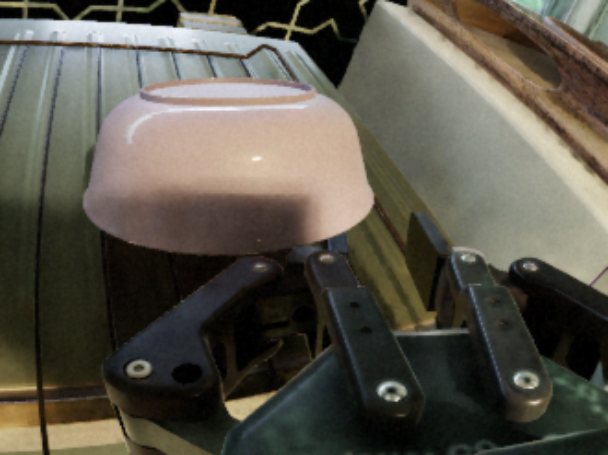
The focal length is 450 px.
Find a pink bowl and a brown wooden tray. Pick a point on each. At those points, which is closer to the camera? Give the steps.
Pink bowl: at (249, 170), depth ≈ 12.6 cm
Brown wooden tray: at (485, 23), depth ≈ 52.1 cm
Depths: 12.6 < 52.1
Closer: pink bowl
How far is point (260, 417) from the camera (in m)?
0.070
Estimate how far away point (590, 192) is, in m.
0.258
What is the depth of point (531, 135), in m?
0.296
